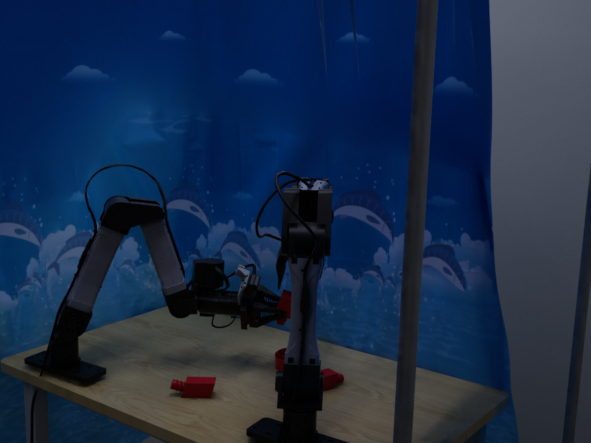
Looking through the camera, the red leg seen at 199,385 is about 1.66 meters away.
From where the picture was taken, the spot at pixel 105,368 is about 1.76 meters away.
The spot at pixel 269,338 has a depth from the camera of 2.03 meters.
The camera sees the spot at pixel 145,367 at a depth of 1.82 meters.
